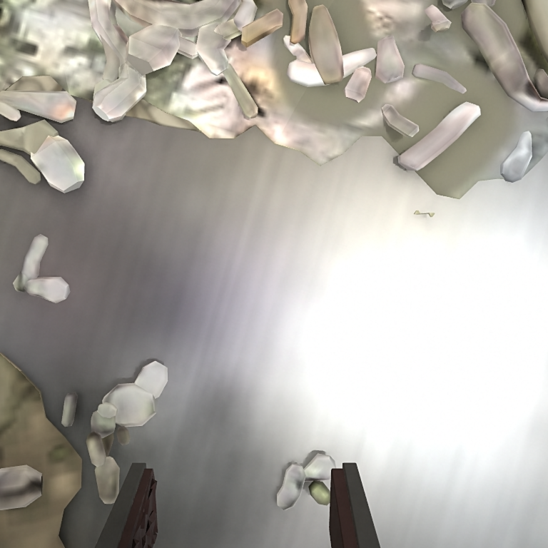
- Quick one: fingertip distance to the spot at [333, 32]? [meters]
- About 0.193 meters.
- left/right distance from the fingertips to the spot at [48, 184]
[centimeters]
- 9.1 centimeters to the left, roughly.
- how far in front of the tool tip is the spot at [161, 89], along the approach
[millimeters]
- Roughly 142 millimeters ahead of the tips.
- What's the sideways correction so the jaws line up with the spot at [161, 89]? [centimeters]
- It's 4.2 centimeters to the left.
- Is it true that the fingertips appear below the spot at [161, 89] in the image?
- Yes.
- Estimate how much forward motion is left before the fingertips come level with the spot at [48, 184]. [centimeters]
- About 12.8 centimeters along the axis.
